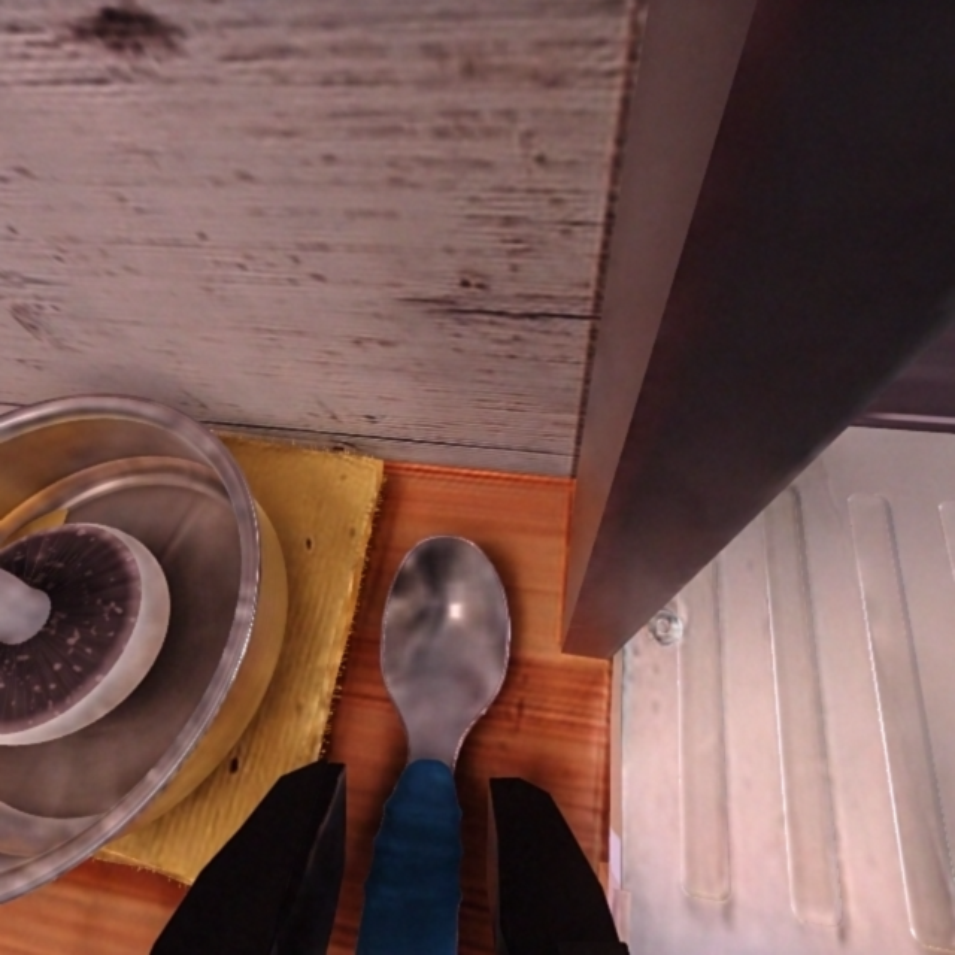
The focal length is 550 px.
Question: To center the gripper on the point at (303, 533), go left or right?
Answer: Left.

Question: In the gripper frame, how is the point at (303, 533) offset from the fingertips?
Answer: Left by 1.3 inches; up by 2.0 inches; forward by 1.6 inches.

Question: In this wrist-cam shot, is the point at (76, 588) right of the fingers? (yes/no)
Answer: No.

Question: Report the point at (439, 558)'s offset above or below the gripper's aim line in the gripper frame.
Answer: Up by 1.8 inches.

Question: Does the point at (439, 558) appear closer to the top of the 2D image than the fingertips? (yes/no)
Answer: Yes.

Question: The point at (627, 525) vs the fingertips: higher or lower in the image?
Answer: Higher.

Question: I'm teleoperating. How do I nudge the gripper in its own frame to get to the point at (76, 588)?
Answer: Left by 2.8 inches; up by 1.8 inches; forward by 0.5 inches.

